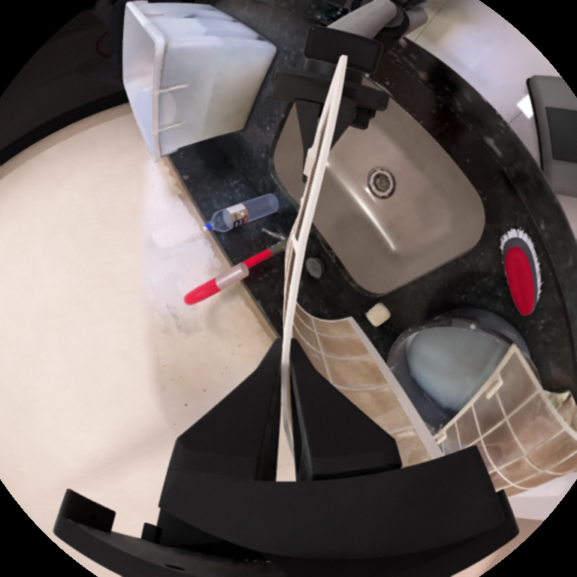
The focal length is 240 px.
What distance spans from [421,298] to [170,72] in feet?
2.210

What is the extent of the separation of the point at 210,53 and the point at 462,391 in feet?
2.802

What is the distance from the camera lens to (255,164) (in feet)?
2.136

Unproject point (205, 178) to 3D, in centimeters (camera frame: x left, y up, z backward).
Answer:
(26.9, 35.7, -68.5)

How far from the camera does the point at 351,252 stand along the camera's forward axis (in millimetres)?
628

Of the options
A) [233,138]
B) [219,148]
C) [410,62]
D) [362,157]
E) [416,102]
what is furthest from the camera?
[219,148]

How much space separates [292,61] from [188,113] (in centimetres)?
26.3

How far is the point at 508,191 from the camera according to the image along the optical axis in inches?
8.37

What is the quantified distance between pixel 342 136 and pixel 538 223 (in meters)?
0.573

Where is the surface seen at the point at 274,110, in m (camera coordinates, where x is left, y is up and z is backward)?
(0.034, 0.442, -0.475)

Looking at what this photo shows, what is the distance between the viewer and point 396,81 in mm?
248

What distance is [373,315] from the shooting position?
558 millimetres

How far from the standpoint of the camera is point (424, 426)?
0.650ft

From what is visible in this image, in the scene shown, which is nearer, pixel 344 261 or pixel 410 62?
pixel 410 62

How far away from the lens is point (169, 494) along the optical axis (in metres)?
0.029

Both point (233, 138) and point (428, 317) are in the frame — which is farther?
point (233, 138)

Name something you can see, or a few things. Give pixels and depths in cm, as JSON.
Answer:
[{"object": "cream soap bar", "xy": [380, 309], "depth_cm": 52.9}, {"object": "clear plastic bottle", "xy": [264, 205], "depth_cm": 63.0}, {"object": "white plastic storage box", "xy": [196, 46], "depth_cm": 25.2}]

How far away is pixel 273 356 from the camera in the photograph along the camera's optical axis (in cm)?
8.9
